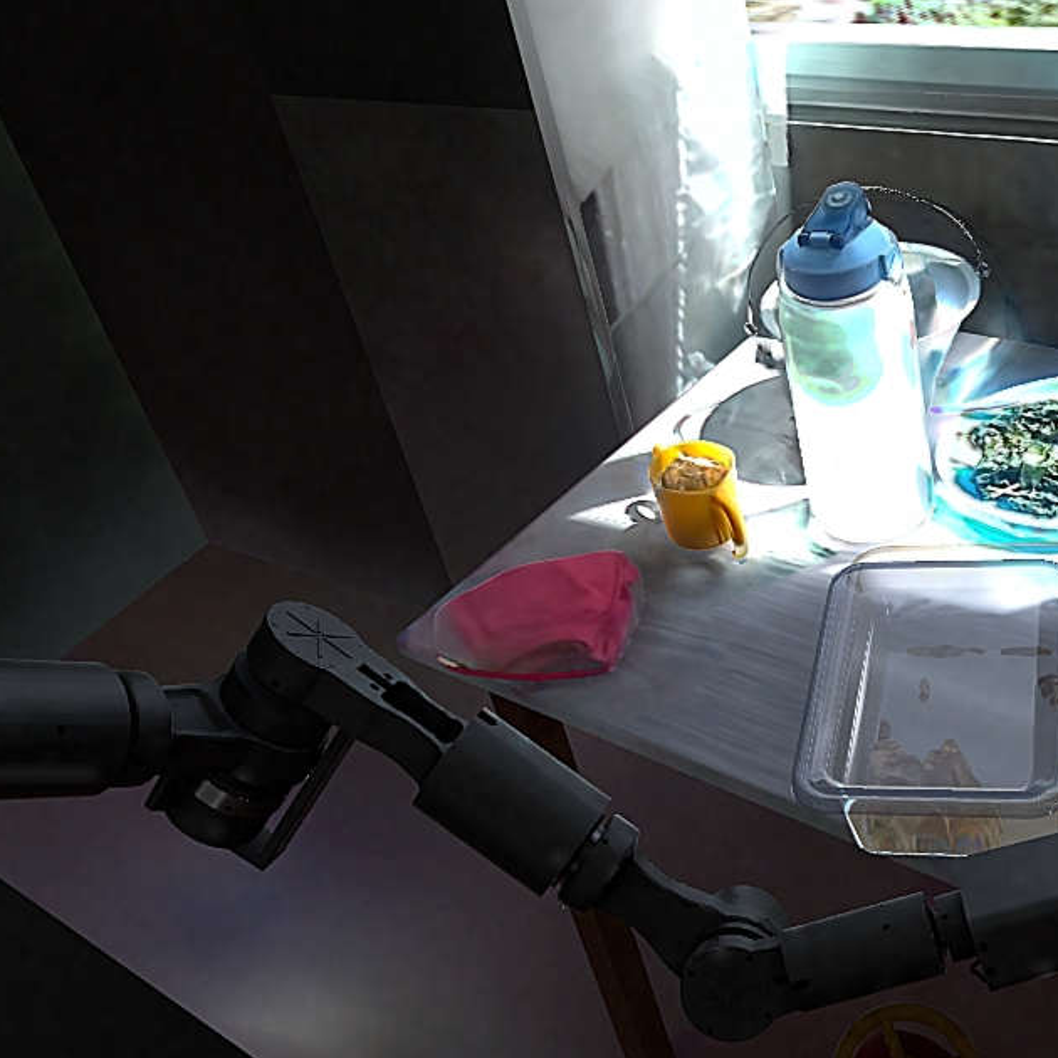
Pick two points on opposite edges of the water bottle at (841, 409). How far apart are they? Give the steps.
Real size ≈ 10.8 cm
Edge pixels: (796, 416), (923, 398)
Size in the image = sqrt((923 - 796)^2 + (416 - 398)^2) = 128 px
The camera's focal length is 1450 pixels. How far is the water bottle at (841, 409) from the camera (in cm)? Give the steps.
Depth = focal length * real size / size in the image = 1450 * 10.8 / 128 = 122.3 cm
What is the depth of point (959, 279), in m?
1.389
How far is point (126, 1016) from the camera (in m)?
0.332
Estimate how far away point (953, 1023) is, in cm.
130.1
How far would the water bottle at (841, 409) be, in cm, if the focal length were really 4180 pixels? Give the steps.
Depth = focal length * real size / size in the image = 4180 * 10.8 / 128 = 352.7 cm
